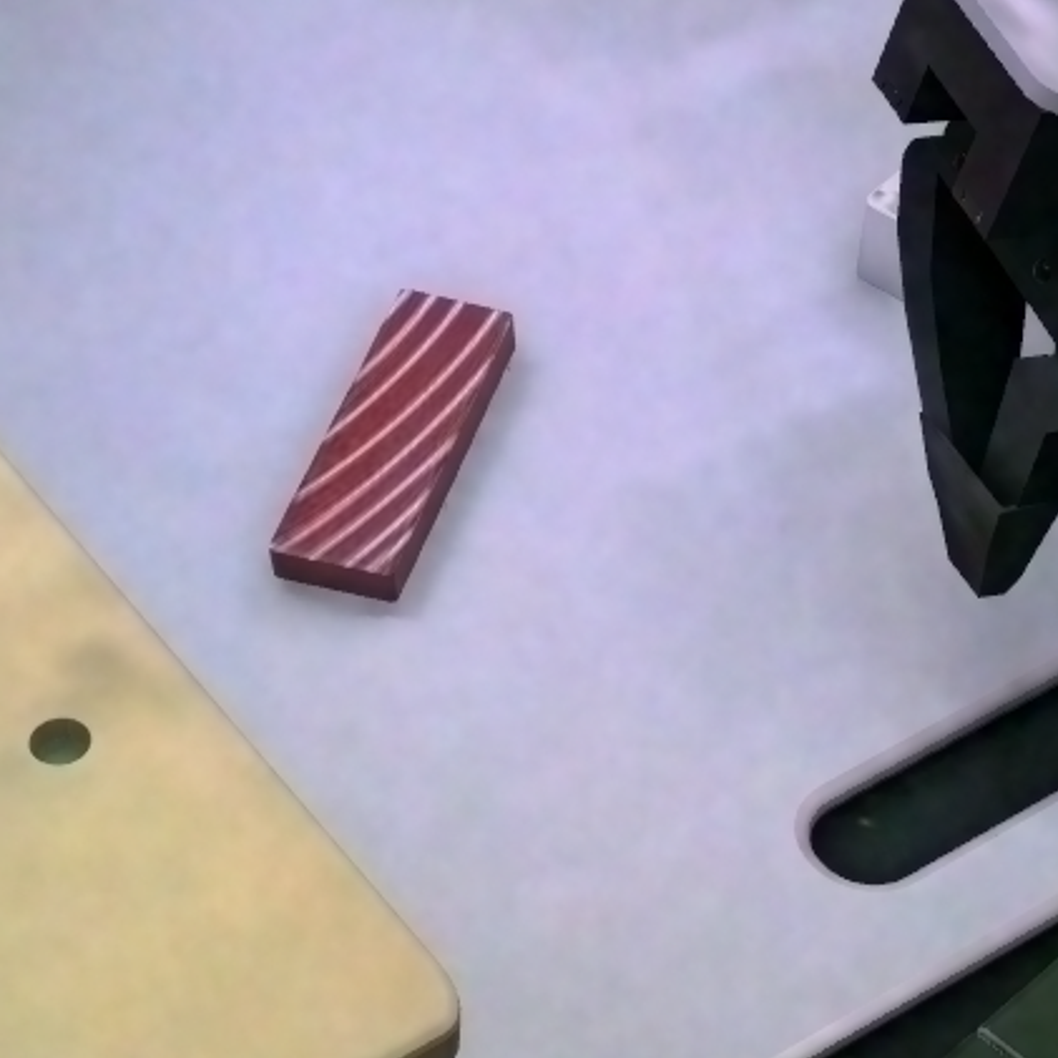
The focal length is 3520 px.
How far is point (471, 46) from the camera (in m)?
0.79
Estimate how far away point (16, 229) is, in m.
0.74
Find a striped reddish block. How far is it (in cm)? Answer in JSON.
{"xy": [370, 483], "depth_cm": 67.4}
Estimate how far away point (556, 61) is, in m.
0.79
